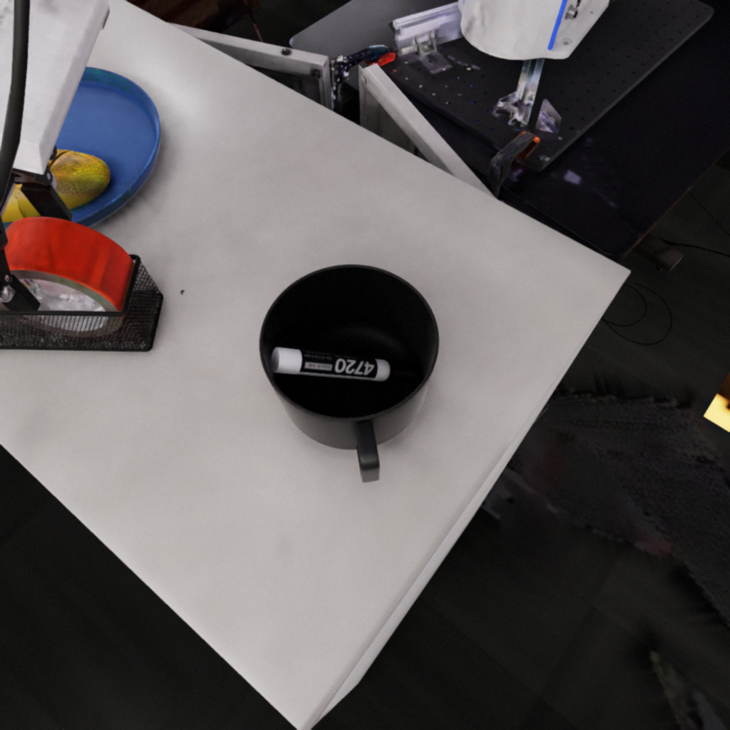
Give me the direct distance from the whiteboard marker seen at (292, 366) to the black wire mesh holder seen at (115, 314). (in centimetres)
=> The whiteboard marker seen at (292, 366) and the black wire mesh holder seen at (115, 314) sit about 15.3 centimetres from each other.
Which of point (282, 107) or the whiteboard marker seen at (292, 366) is the shorter distance from the camera?
=> Between point (282, 107) and the whiteboard marker seen at (292, 366), the lens is nearest to the whiteboard marker seen at (292, 366).
So is the black wire mesh holder seen at (115, 314) further from the camera than 70 centimetres, would you say? Write 1 for yes and 0 for no.
=> 0
Camera distance of point (271, 571), in centimetres?
=> The range from the camera to point (271, 571) is 42.4 centimetres.
How far does point (263, 333) lie from the point of view of this shot, in centimetres?
=> The range from the camera to point (263, 333) is 41.4 centimetres.
Work out how far point (262, 351) is from the camera's viewpoint. (in centimetres)
=> From the viewpoint of this photo, point (262, 351) is 40.8 centimetres away.
What is the depth value of point (449, 471), in centimetres?
=> The range from the camera to point (449, 471) is 45.5 centimetres.
Please tell me the depth of point (276, 455) as seen from the camera. (in centimetres)
=> Point (276, 455) is at a depth of 46.4 centimetres.
